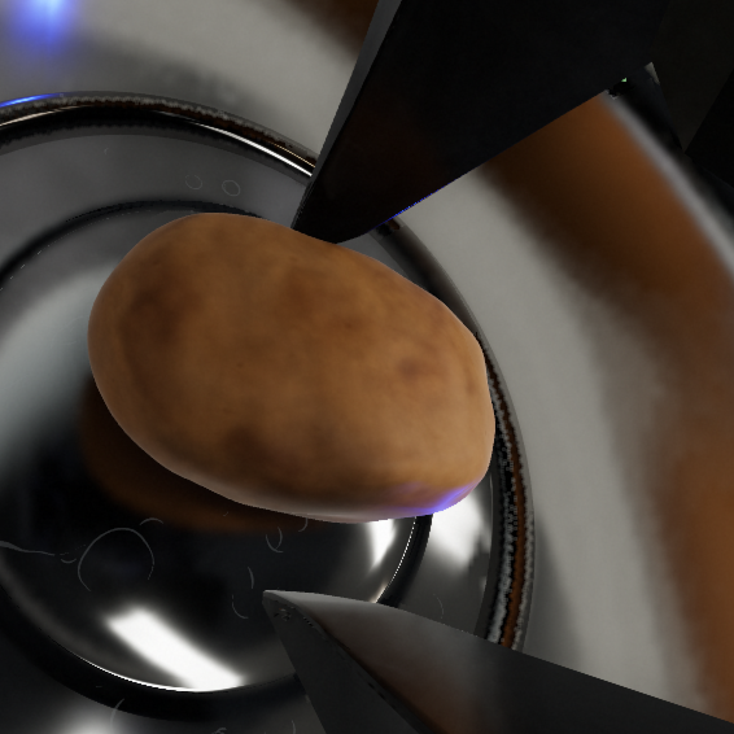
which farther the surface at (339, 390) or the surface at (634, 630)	the surface at (634, 630)
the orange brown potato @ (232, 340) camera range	2.7in
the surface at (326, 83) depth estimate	5.6in
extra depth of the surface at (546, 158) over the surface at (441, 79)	2.6in
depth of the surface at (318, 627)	2.3in
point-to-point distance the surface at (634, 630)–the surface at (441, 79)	4.9in
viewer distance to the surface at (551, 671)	2.4in
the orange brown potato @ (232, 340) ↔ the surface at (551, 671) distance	2.3in
